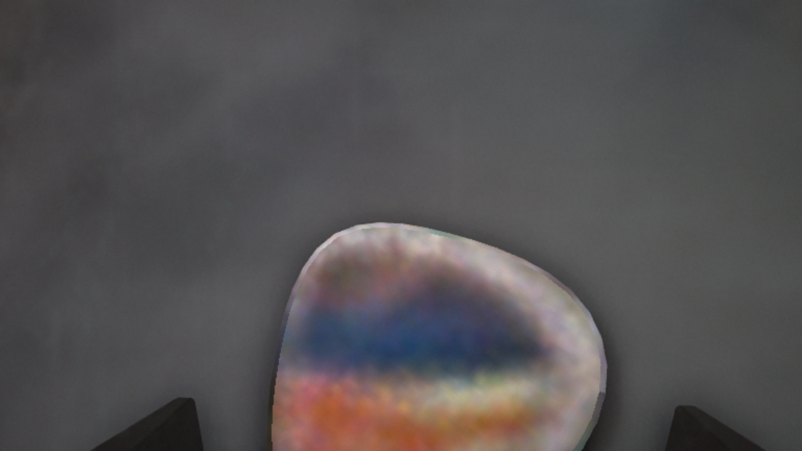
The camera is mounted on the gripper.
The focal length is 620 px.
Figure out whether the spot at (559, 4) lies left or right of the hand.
Right
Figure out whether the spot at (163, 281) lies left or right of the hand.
Left
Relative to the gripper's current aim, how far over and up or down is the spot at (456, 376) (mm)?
Right: 5 millimetres, up: 3 millimetres
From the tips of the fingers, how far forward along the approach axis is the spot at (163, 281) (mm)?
31 millimetres
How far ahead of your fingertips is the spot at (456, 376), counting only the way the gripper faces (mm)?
11 millimetres
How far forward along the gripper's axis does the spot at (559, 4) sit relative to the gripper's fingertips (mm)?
77 millimetres
